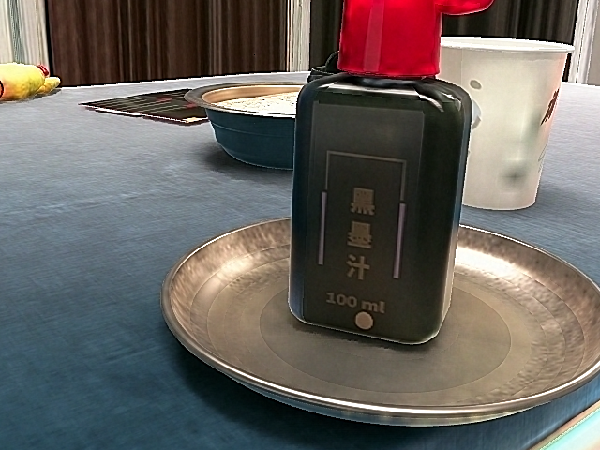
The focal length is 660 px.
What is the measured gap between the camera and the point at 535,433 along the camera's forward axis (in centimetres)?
19.2

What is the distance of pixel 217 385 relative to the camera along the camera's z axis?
178 millimetres

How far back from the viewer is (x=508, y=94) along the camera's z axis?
0.302 metres

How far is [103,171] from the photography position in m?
0.377

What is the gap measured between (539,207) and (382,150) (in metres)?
0.186

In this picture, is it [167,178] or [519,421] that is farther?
[167,178]

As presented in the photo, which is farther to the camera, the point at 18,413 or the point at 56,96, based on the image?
the point at 56,96

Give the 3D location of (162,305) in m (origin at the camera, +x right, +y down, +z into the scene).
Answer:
(-0.038, 0.022, 0.189)

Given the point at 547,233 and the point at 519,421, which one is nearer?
the point at 519,421

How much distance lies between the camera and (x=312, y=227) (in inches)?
7.54

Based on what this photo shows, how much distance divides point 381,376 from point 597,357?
0.057 m

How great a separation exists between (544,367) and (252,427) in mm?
86

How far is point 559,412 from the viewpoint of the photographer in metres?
0.199

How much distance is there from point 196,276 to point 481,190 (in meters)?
0.165

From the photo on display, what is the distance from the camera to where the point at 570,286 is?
0.712 ft

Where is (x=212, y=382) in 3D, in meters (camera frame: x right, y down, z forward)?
(-0.023, 0.042, 0.180)

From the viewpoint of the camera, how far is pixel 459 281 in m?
0.242
